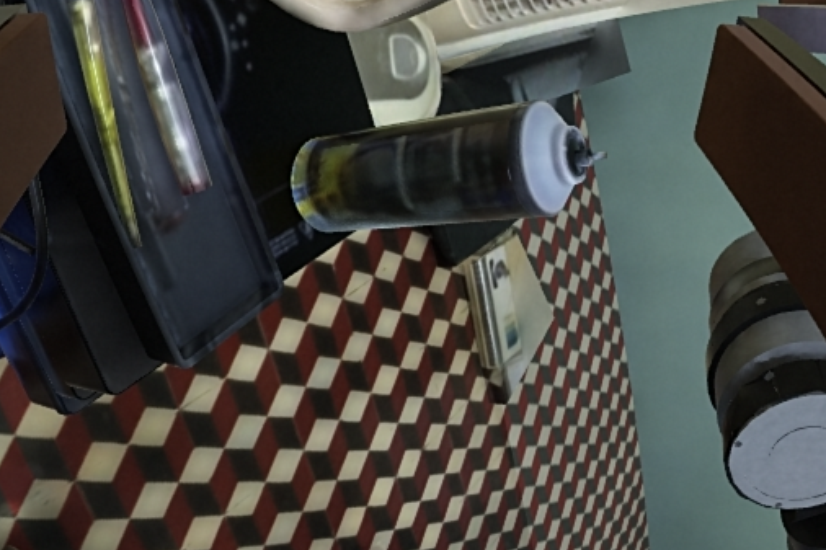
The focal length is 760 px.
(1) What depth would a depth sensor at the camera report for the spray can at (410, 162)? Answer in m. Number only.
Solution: 0.465
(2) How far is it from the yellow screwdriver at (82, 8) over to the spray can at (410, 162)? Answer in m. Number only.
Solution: 0.214
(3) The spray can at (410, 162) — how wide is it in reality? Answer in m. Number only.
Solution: 0.067
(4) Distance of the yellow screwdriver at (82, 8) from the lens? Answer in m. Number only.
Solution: 0.369
